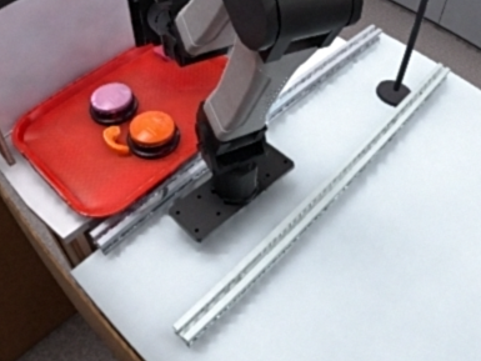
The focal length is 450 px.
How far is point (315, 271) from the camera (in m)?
0.620
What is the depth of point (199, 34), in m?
0.479
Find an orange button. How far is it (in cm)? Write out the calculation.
Pixel: (149, 136)
Endpoints: (127, 135), (180, 135)
Size in pixels = 180 - 127 = 53 px
True size ≈ 8.5 cm
Depth = focal length * true size / size in pixels = 450 * 8.5 / 53 = 72.2 cm
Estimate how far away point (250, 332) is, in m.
0.566
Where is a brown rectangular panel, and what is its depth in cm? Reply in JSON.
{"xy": [24, 295], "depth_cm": 106.4}
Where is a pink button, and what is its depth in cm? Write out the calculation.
Pixel: (105, 113)
Endpoints: (90, 104), (138, 104)
Size in pixels = 138 - 90 = 48 px
True size ≈ 8.3 cm
Depth = focal length * true size / size in pixels = 450 * 8.3 / 48 = 77.8 cm
